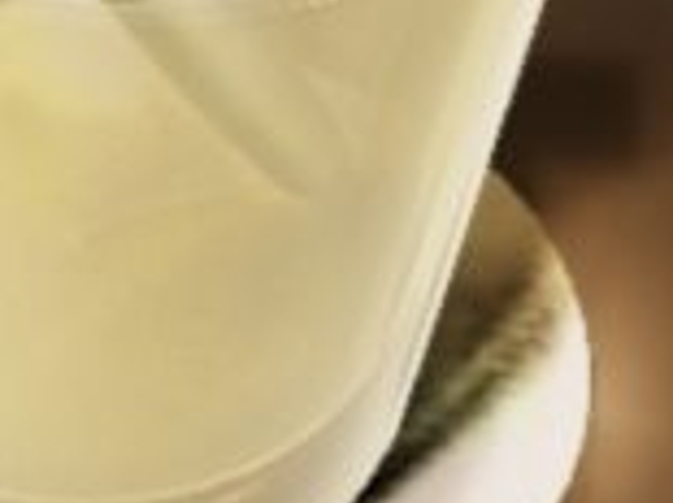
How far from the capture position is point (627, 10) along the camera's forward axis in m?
0.292

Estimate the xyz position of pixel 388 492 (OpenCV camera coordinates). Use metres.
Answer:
(0.005, 0.023, 0.251)

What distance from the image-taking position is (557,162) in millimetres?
279

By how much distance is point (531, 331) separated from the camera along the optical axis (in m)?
0.263

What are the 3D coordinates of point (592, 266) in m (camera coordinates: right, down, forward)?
(0.025, 0.002, 0.271)

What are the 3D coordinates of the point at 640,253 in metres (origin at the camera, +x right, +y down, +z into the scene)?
(0.030, 0.000, 0.273)

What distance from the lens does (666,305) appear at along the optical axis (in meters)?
0.270

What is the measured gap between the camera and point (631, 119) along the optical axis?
283 mm

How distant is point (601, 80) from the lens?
286mm

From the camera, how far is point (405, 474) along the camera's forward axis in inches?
9.92

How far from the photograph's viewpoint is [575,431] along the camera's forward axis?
0.844ft

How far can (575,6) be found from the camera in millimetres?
291
